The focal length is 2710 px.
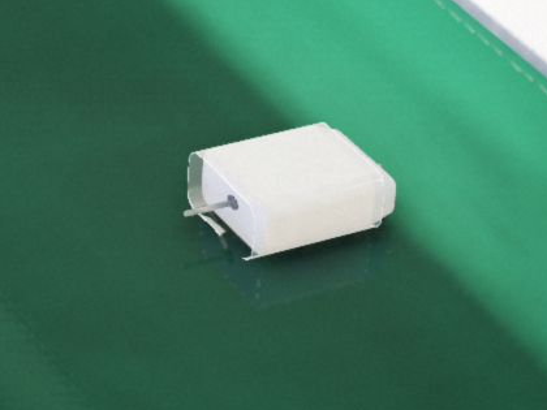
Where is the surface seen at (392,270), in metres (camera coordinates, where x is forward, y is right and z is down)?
(0.826, 0.036, 0.020)

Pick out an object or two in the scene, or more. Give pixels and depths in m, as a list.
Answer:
- white rounded box (318, 177): 0.830 m

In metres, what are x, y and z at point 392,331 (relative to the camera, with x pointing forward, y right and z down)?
(0.798, 0.035, 0.037)

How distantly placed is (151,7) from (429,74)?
10.4 centimetres

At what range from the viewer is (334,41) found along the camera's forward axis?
3.119 ft

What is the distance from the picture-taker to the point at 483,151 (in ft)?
2.926

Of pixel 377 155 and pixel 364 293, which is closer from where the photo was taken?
pixel 364 293

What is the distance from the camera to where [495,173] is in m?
0.880

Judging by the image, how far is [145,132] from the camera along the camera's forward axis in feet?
2.911

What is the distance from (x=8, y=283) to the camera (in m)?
0.805

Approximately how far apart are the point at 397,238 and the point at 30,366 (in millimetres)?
134

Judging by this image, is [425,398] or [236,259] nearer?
[425,398]

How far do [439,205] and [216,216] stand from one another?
72 mm

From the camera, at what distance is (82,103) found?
0.900 meters

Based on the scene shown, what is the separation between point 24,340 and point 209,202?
0.310 ft

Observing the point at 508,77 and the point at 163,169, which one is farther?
the point at 508,77

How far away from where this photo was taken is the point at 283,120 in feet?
2.953

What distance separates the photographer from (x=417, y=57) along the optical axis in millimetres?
944
